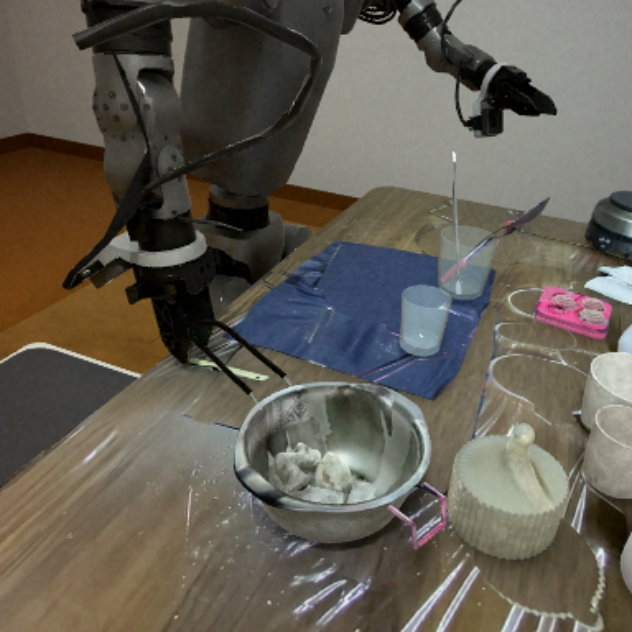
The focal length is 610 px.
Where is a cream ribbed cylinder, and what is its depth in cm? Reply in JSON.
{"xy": [502, 489], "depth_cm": 41.7}
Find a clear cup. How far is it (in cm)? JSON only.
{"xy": [428, 333], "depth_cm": 62.2}
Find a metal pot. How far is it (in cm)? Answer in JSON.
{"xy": [379, 438], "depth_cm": 48.1}
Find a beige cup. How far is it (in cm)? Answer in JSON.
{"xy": [626, 463], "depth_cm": 46.5}
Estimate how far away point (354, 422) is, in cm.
48.8
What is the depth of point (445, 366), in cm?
62.9
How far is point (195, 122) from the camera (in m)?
0.758
